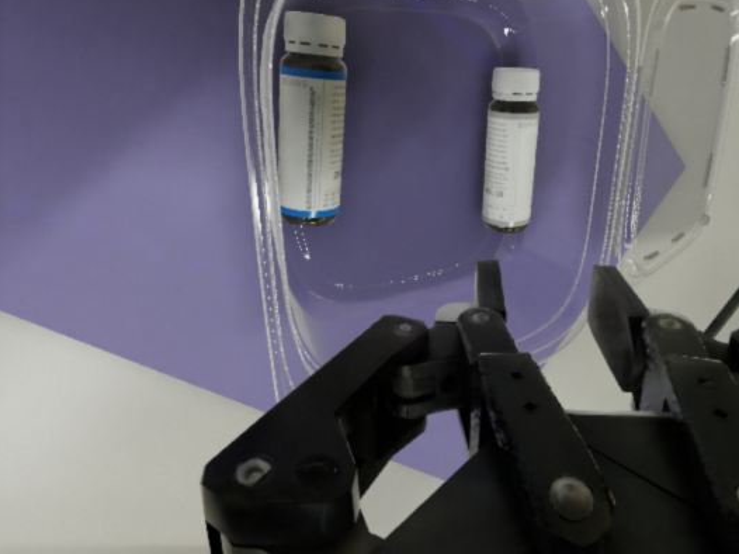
Operator: In the gripper's own coordinates, how far up or down is the white-labeled bottle at x=521, y=137 from its approach axis?
Robot: Up 3.8 cm
Operator: Looking at this photo, what's the depth of pixel x=160, y=502?
Robot: 23.3 cm
Operator: Camera frame question: should the TCP go up or down to point at pixel x=160, y=502?
Robot: Down
Operator: The white-labeled bottle at x=521, y=137 is how far from the camera?
Robot: 23.6 cm
Operator: how much do we shift the wrist sideways to center the fingers on pixel x=160, y=502
Robot: Left 16.2 cm
